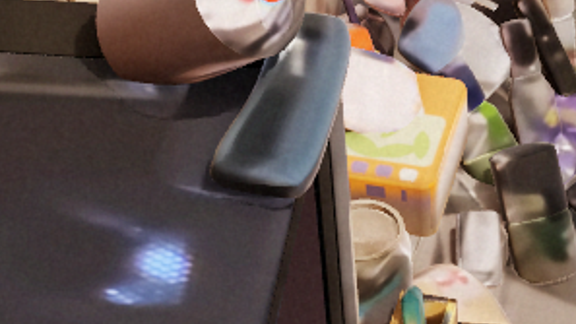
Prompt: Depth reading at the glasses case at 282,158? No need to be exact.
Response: Close to 4 feet.

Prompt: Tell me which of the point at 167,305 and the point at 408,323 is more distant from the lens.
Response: The point at 408,323 is further away.

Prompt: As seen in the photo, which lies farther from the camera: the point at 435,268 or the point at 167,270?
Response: The point at 435,268, I'd say.

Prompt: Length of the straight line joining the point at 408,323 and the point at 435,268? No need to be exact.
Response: 1 foot

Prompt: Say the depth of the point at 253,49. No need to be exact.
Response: It's 4 feet away.

